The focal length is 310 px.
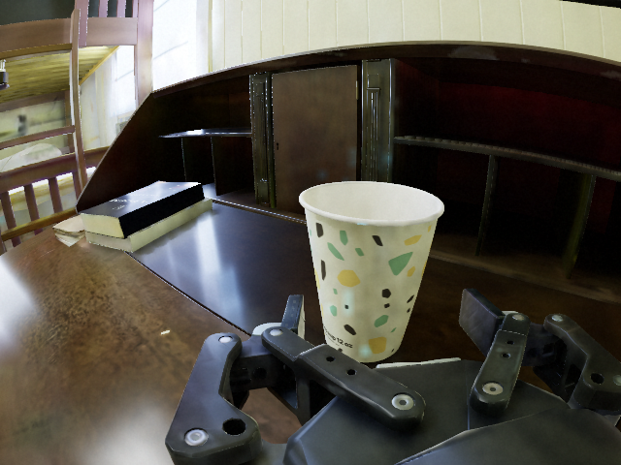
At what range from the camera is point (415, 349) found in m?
0.21

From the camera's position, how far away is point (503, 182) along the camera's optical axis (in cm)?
49.5

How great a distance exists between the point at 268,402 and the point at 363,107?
342 mm

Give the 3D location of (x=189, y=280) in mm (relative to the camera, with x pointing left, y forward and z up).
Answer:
(129, 313, -51)

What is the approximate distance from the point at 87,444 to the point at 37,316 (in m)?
0.21

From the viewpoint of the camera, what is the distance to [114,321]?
0.835 ft

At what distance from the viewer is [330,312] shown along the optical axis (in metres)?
0.20

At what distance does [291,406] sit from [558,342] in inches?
4.70

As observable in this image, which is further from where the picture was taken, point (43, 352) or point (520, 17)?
point (520, 17)

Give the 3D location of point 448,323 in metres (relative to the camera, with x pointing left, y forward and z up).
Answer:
(-0.117, 0.239, -0.077)

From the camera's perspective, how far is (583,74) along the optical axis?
0.20 meters

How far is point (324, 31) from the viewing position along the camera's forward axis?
25.42 inches

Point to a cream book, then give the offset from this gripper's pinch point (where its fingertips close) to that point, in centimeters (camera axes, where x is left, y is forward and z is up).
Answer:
(148, 232), offset (26.7, 23.1, 3.9)

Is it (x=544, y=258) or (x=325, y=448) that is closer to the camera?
(x=325, y=448)

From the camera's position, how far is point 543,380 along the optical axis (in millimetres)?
97

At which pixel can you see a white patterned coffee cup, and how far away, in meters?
(388, 257), 0.160 meters

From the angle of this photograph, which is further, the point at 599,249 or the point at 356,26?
the point at 356,26

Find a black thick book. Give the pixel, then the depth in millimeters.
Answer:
[103,218], 367 millimeters

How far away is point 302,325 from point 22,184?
1.20m

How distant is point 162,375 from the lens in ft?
0.65
